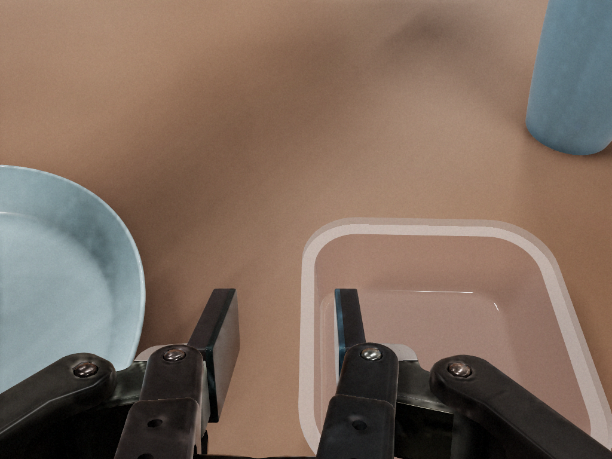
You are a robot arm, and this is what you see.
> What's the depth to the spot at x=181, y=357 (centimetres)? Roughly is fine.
~12 cm.
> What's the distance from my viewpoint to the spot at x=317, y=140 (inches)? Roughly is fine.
~13 in.
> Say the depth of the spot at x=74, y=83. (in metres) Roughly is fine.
~0.36 m.
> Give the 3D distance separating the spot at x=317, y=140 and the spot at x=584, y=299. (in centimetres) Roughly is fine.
~17 cm.
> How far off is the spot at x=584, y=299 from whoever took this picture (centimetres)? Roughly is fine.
~25 cm.
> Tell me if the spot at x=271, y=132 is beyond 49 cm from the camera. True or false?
False.
